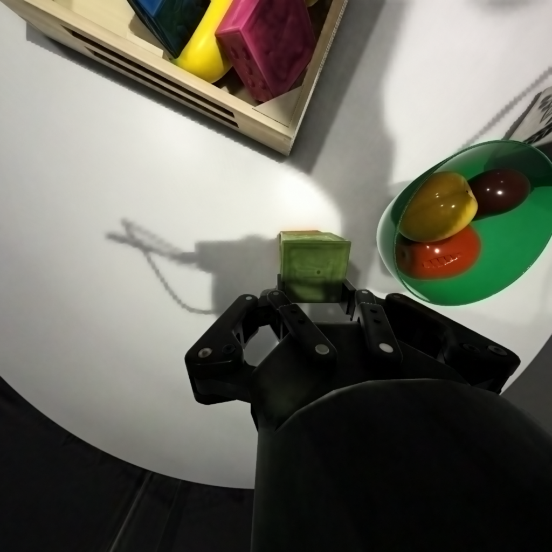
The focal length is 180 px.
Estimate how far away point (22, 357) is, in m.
0.311
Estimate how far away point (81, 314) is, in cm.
28.5
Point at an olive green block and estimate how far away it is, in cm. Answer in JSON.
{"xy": [308, 255], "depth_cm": 14.0}
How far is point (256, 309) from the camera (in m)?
0.116
